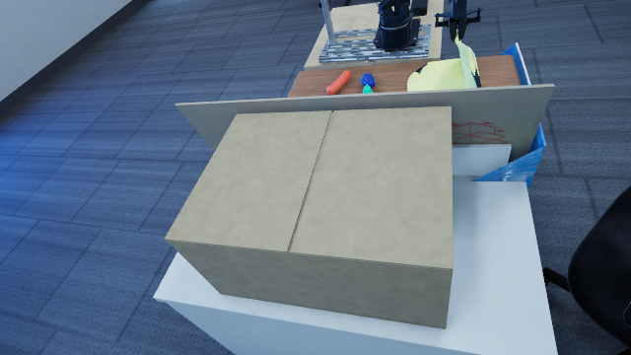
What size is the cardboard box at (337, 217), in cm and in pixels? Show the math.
Physical span ≈ 49.7 cm
Edges: (176, 217), (452, 217)
Apparent span = 452 - 176 = 276 px
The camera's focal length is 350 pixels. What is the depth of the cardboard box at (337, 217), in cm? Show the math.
Depth = focal length × physical span / apparent span = 350 × 49.7 / 276 = 63.0 cm
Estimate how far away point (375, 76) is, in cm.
107.9
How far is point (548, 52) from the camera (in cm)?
198.8
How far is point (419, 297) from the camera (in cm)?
57.9
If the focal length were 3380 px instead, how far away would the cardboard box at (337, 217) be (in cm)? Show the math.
Depth = focal length × physical span / apparent span = 3380 × 49.7 / 276 = 608.6 cm
